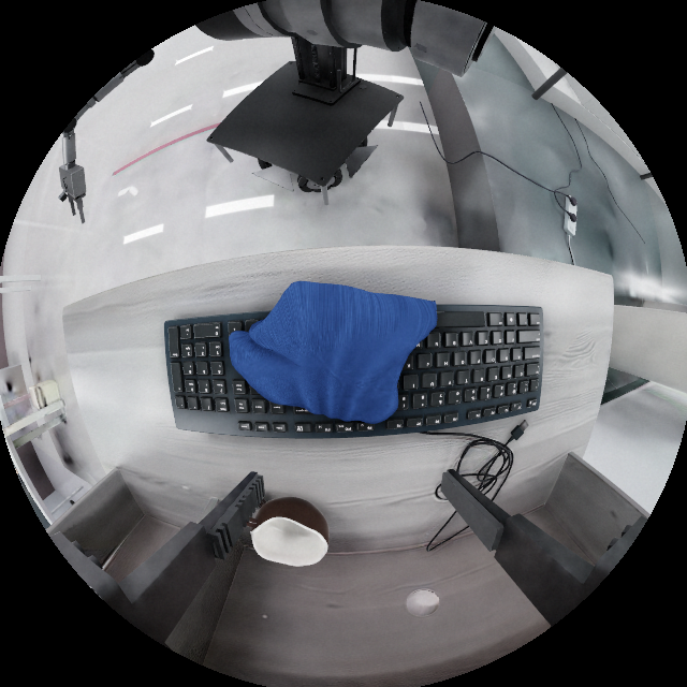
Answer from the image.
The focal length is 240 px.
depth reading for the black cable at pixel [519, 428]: 256 mm
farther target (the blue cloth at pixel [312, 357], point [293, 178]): point [293, 178]
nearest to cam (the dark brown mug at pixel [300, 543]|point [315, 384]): point [315, 384]
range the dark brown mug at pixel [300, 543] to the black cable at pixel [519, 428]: 352 mm
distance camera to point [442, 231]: 896 mm
